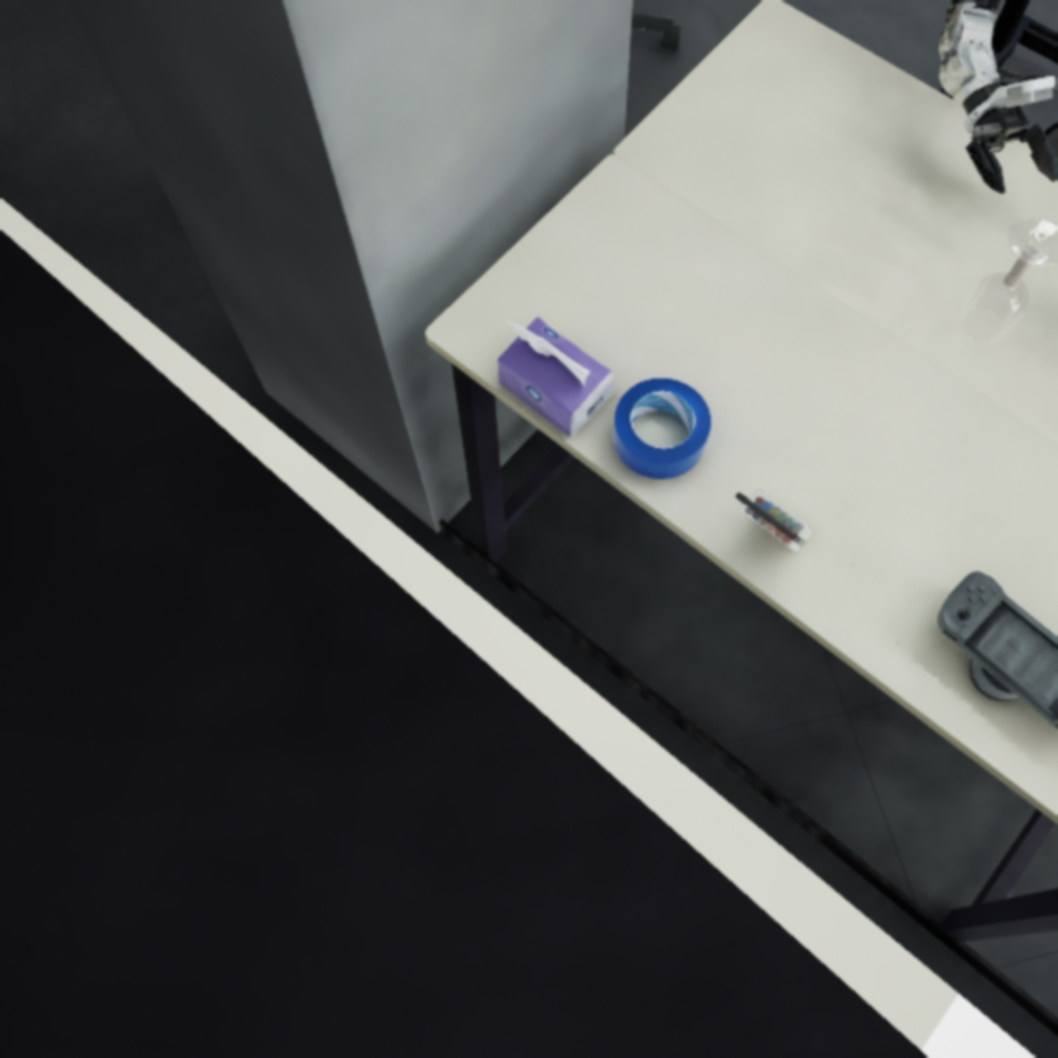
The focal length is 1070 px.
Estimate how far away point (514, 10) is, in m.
1.30
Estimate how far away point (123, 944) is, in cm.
187.5
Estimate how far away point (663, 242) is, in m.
1.49
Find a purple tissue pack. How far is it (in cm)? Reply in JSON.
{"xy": [576, 382], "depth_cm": 132.8}
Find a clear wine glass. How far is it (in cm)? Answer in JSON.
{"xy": [994, 319], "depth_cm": 135.6}
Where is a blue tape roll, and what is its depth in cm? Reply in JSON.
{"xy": [650, 467], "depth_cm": 131.9}
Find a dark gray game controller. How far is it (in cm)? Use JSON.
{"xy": [1024, 648], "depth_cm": 119.8}
